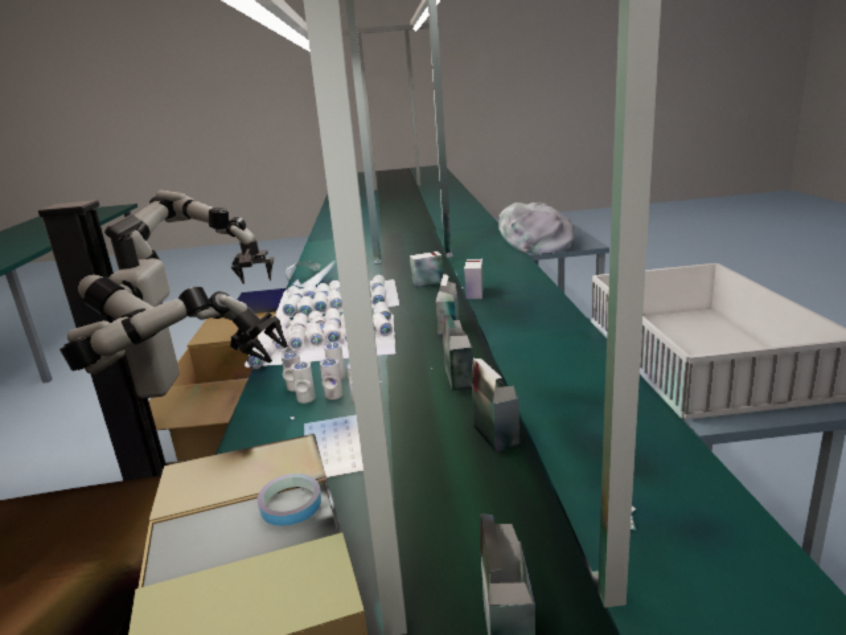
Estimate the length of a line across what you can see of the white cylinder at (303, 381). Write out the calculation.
Real span: about 11.1 cm
Opposite edges: (300, 361), (307, 403)
Apparent span = sqrt((307 - 300)^2 + (403 - 361)^2) = 43 px
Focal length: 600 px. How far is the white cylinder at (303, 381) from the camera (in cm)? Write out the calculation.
Distance from the camera = focal length * real span / apparent span = 600 * 11.1 / 43 = 154.9 cm
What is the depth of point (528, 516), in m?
1.082
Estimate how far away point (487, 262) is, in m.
2.589
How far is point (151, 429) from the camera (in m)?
2.070
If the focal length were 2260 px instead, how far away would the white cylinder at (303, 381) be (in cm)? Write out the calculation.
Distance from the camera = focal length * real span / apparent span = 2260 * 11.1 / 43 = 583.4 cm
